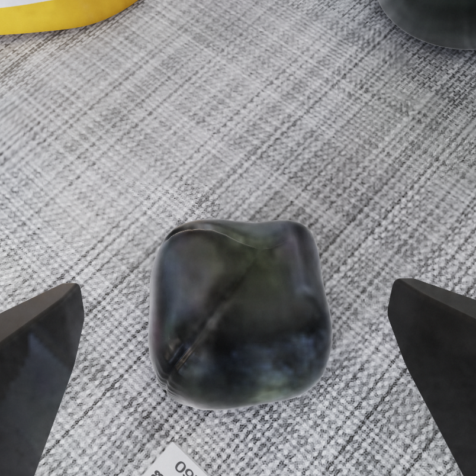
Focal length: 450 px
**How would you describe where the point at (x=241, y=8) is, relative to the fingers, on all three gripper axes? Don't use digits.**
Right ten millimetres; up seventy-four millimetres; forward one hundred fifty-three millimetres.

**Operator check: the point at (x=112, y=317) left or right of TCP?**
Left.

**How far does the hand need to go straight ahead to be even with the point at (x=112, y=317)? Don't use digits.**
Forty millimetres.

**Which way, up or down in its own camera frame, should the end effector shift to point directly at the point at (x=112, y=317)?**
Down.

